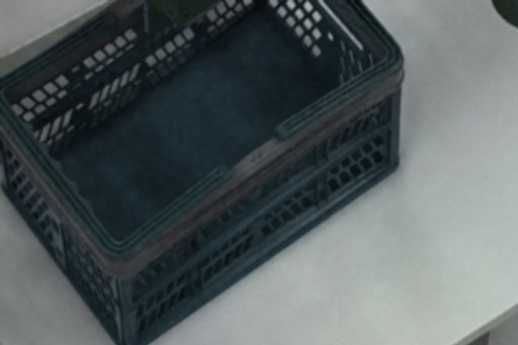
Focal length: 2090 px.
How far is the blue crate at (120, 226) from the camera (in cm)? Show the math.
Real size: about 35.0 cm
Opposite edges: (36, 237), (366, 6)
Size in pixels = sqrt((366 - 36)^2 + (237 - 6)^2) = 403 px
Depth = focal length * real size / size in pixels = 2090 * 35.0 / 403 = 181.5 cm
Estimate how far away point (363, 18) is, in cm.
174.3
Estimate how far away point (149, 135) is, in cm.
186.3
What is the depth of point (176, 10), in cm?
162.8
